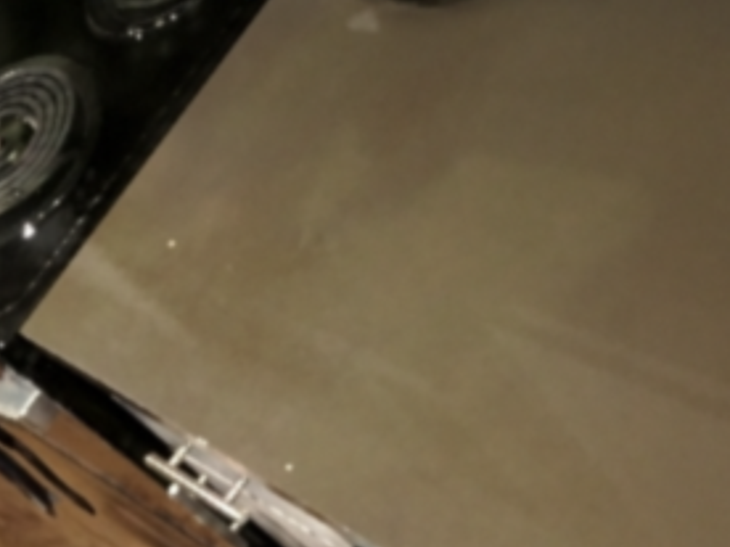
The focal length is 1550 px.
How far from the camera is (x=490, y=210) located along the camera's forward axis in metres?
1.110

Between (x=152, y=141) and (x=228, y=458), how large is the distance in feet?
1.171

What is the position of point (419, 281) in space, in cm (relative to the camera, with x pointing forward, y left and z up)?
(110.4, -3.7, -0.6)

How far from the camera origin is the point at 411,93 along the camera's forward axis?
3.991ft

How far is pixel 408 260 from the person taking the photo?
1120 mm

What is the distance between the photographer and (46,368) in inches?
52.12

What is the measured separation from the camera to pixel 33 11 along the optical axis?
5.131ft

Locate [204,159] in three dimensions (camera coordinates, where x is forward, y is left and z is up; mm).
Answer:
(1293, 133, 95)

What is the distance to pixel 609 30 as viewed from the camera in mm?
1154

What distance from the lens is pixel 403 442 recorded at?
1031mm

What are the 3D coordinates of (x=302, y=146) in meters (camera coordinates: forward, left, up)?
(1.243, 0.050, 0.101)

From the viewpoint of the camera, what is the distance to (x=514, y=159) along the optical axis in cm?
112.7

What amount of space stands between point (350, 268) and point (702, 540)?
35.0cm

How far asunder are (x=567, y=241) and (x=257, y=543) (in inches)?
25.21

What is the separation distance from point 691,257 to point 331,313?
0.256 meters

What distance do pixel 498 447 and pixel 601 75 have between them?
0.970 ft

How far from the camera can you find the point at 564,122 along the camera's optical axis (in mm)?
1124
